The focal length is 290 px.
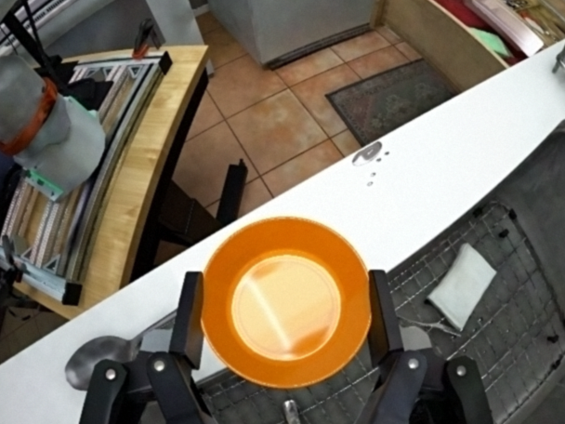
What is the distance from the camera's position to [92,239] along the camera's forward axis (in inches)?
16.70

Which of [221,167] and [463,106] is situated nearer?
[463,106]

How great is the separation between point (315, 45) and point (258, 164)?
2.536ft

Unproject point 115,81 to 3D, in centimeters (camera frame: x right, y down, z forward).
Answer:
(-33.7, -26.6, 49.1)

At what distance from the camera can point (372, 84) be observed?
1342 mm

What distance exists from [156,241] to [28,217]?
572mm

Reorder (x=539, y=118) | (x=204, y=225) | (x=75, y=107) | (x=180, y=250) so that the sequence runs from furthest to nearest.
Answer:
1. (x=180, y=250)
2. (x=204, y=225)
3. (x=75, y=107)
4. (x=539, y=118)

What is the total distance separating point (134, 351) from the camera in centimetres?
18.7

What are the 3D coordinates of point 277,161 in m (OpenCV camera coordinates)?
(-0.022, -0.217, 1.248)

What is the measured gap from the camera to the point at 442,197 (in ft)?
0.683

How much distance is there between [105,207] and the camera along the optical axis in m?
0.448

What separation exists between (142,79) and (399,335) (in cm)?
59.8

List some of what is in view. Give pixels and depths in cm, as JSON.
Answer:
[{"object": "metal dish rack", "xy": [558, 59], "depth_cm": 22.3}, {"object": "white sponge", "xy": [461, 284], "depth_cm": 37.2}, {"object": "sink grid", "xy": [479, 212], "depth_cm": 41.6}, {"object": "orange bowl", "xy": [253, 311], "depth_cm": 14.2}, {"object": "long pale box", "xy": [525, 40], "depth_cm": 36.2}]

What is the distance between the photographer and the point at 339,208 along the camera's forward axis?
0.211 metres

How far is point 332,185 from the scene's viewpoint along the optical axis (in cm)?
21.7

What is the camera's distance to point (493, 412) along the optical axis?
13.24 inches

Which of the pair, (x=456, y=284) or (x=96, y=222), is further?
(x=96, y=222)

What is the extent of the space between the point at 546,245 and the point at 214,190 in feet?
3.787
